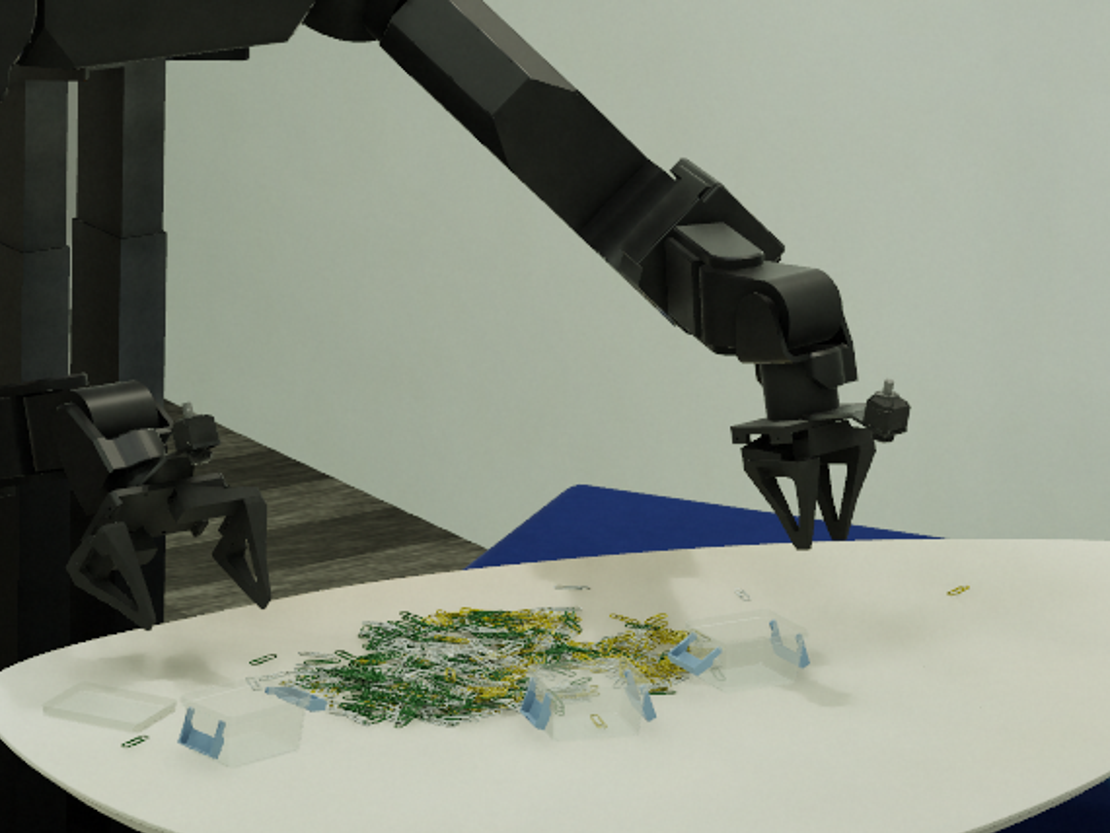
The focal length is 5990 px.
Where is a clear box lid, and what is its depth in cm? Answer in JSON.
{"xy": [96, 711], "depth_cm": 439.1}
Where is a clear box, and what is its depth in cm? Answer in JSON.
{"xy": [735, 660], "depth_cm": 449.0}
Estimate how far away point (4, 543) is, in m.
4.982
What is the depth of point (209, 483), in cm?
447.3
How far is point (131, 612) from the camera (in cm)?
441.4
